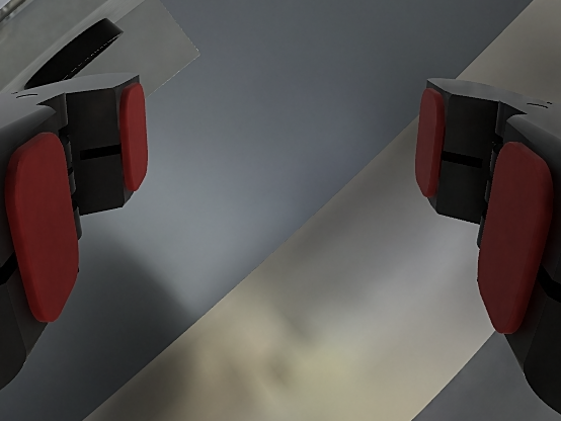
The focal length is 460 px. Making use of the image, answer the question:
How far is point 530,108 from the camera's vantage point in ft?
0.329

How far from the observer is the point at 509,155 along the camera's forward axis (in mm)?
81

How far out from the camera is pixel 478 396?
31.8 centimetres

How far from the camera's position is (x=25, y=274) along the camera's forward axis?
0.233ft

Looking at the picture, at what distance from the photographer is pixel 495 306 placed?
8.3cm

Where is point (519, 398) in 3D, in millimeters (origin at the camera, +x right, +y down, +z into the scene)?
(177, 140, 294)

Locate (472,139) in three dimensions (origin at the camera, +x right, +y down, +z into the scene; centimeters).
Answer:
(5.6, -2.0, 12.6)

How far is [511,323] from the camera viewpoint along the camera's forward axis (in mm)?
74

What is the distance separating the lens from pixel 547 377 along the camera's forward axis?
2.62 inches

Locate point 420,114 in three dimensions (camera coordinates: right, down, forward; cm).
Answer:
(5.0, -3.4, 15.7)

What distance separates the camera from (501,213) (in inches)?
3.32

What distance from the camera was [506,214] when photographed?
0.267 ft
